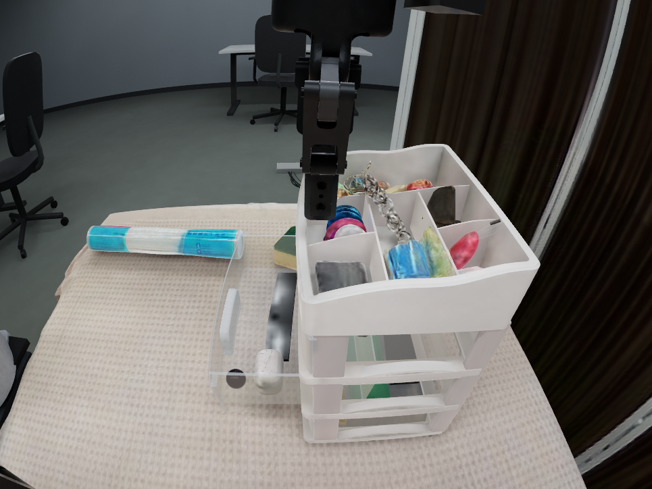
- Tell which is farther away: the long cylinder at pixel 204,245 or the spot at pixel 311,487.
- the long cylinder at pixel 204,245
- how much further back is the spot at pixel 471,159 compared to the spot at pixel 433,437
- 48.0 centimetres
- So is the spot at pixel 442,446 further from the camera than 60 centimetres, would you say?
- no
